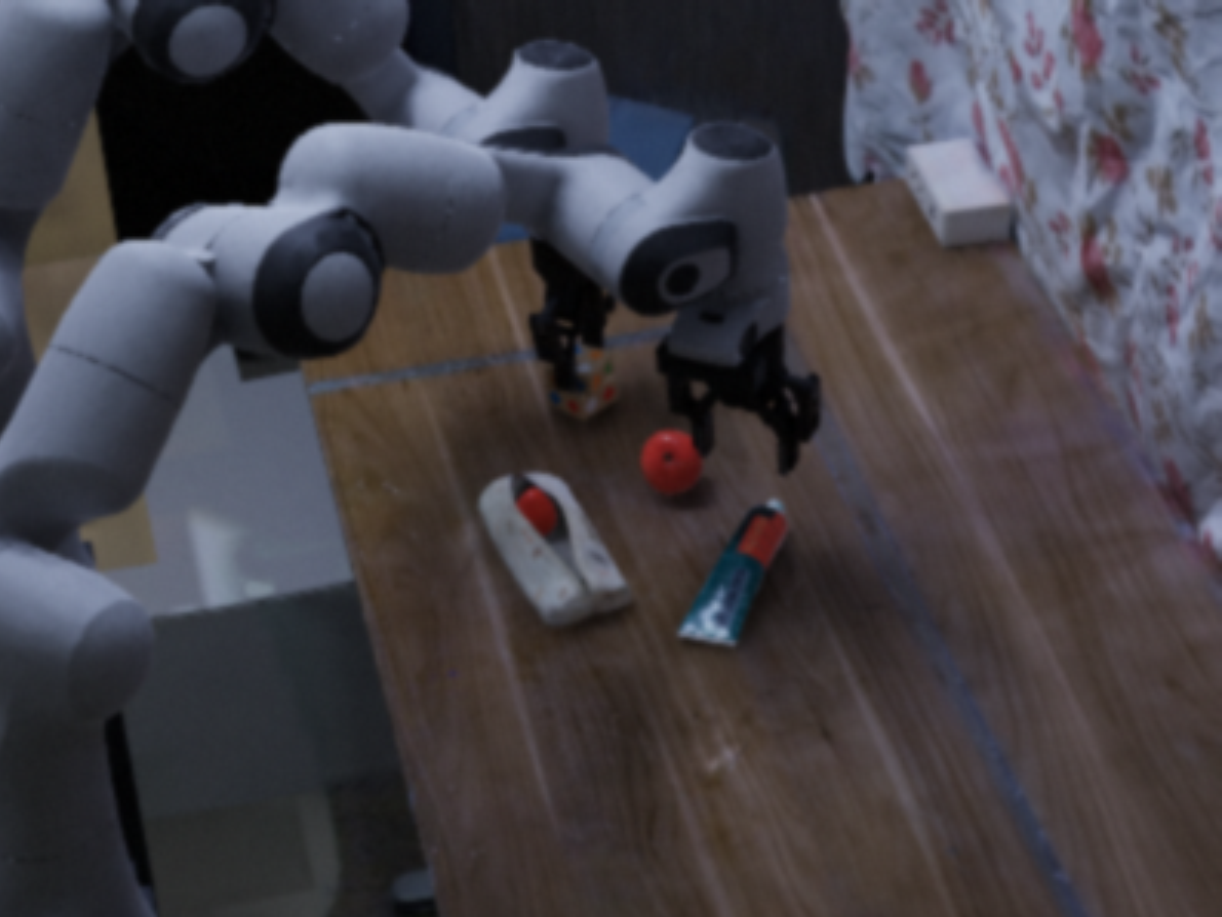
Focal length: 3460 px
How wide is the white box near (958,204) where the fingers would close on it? about 8 cm
